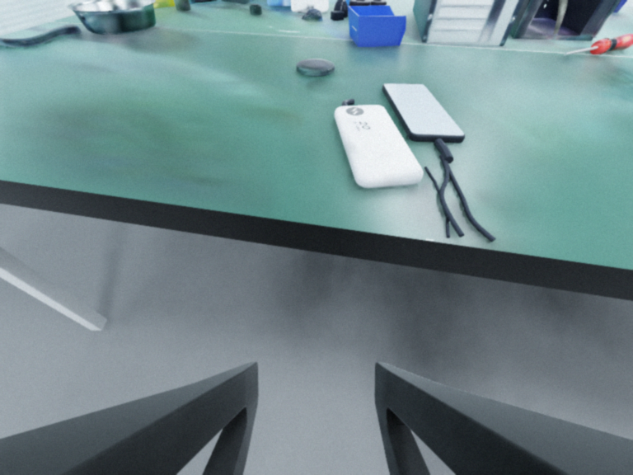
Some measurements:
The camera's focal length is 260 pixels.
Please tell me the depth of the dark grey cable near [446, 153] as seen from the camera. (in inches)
11.6 inches
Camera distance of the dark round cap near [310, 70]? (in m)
0.460 metres
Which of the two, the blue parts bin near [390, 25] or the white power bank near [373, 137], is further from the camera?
The blue parts bin
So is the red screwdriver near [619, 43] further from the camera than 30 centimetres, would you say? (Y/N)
Y
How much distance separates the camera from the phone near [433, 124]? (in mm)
336 millimetres
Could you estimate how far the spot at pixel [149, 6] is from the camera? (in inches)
25.1 inches
